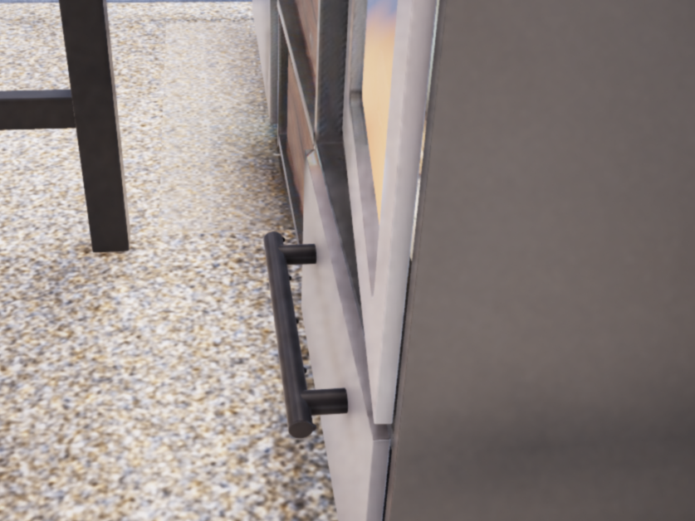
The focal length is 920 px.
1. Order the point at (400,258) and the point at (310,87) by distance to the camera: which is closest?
point at (400,258)
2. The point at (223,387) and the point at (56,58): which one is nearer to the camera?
point at (223,387)
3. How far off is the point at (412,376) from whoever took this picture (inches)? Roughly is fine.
16
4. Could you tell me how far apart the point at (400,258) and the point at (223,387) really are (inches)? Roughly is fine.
15
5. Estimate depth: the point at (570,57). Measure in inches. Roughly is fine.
13
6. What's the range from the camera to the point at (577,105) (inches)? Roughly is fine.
14
